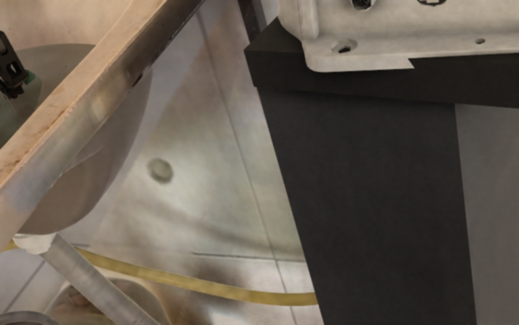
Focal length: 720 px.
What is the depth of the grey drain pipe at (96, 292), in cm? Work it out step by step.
True size: about 3.6 cm
Edges: (89, 300), (108, 279)
Size in pixels = sqrt((108 - 89)^2 + (300 - 279)^2) = 28 px
Depth = focal length * true size / size in pixels = 720 * 3.6 / 28 = 92.6 cm
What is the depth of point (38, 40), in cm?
93.5
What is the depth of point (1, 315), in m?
0.996
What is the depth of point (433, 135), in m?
0.447
